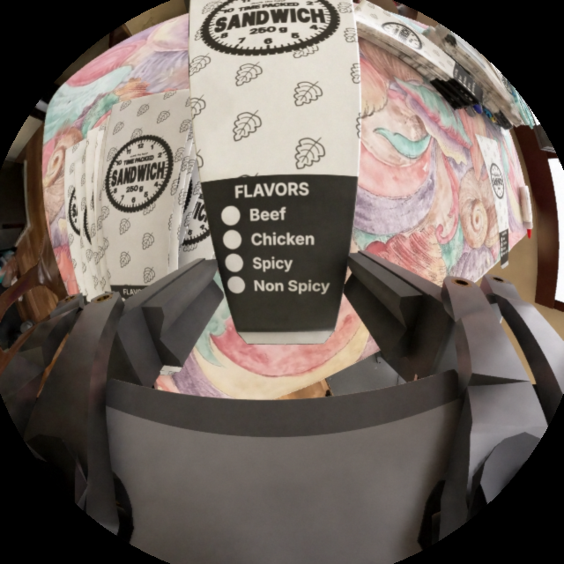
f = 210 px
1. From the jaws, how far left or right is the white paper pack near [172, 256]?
left: 10.1 cm
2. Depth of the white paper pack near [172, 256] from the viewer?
17.2 cm
